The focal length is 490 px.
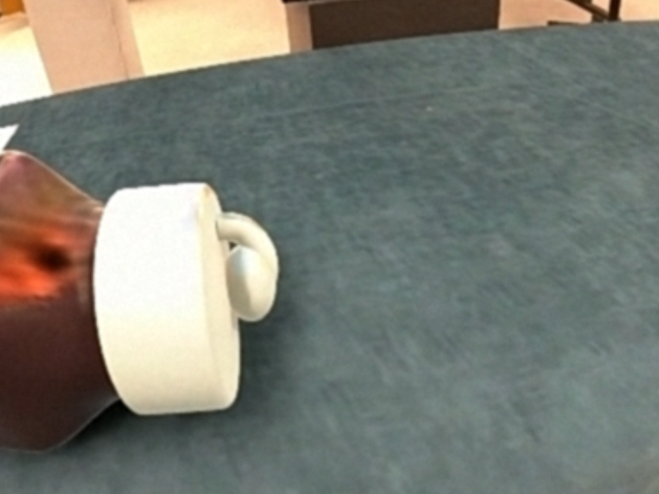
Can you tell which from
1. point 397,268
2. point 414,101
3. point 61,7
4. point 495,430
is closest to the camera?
point 495,430

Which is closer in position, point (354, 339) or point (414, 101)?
point (354, 339)

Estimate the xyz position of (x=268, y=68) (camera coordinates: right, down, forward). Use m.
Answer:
(-0.026, -0.078, 0.203)

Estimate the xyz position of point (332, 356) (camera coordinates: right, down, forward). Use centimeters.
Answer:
(0.1, 2.3, 10.0)

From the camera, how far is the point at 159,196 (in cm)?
7.2

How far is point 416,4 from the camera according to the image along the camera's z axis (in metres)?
0.292

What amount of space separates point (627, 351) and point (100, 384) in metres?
0.103

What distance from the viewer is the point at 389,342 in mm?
102

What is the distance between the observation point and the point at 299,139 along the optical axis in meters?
0.159

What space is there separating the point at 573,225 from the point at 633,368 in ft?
0.149

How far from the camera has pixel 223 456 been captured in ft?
0.275

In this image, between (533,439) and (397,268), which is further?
(397,268)

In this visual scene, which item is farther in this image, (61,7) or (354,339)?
(61,7)

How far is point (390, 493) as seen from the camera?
0.079 meters

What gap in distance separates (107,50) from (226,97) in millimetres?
270

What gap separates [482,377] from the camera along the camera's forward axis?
94 millimetres

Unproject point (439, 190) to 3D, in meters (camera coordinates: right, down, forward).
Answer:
(0.031, -0.015, 0.137)

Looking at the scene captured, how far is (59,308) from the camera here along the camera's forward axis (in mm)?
63

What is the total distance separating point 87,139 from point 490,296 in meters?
0.151

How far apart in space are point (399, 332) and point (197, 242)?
0.054 meters

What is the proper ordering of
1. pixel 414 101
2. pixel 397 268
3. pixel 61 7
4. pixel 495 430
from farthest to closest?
pixel 61 7 → pixel 414 101 → pixel 397 268 → pixel 495 430

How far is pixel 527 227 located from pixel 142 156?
0.406 feet

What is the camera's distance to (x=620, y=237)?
0.388 feet
